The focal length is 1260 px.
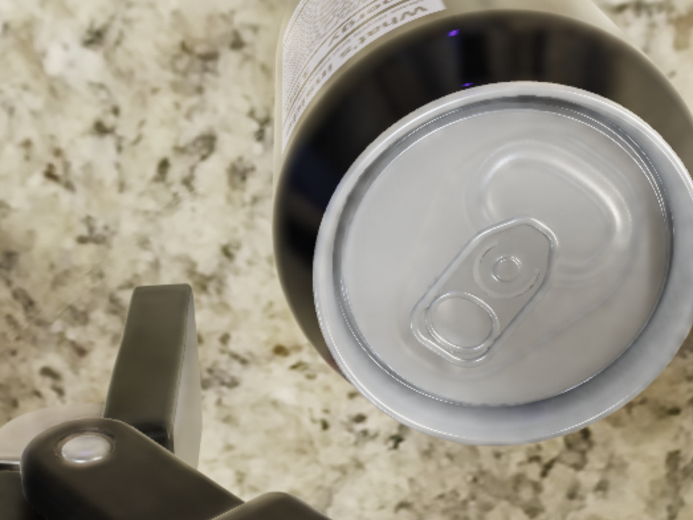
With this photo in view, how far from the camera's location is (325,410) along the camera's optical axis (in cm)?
32.3

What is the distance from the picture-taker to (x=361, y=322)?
0.18 meters

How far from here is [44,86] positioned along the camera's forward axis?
0.29 metres

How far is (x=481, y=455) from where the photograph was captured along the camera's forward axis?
0.33m

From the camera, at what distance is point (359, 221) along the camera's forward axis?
17.4cm

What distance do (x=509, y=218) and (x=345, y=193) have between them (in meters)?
0.02

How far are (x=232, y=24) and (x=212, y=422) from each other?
104mm

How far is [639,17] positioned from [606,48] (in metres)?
0.12

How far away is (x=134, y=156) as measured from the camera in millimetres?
293

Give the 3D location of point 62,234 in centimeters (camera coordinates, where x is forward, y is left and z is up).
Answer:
(30.0, 6.8, 0.6)

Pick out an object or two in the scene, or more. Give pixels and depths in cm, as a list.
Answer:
- black can (543, 293): 17.8 cm

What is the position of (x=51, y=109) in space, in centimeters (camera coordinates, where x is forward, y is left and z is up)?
(28.8, 6.8, 3.5)

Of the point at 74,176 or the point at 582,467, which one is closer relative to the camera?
the point at 74,176

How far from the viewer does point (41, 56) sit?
0.28 meters

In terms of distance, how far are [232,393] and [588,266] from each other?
0.524 ft

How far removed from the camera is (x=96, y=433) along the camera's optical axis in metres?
0.12

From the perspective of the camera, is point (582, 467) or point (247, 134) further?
point (582, 467)
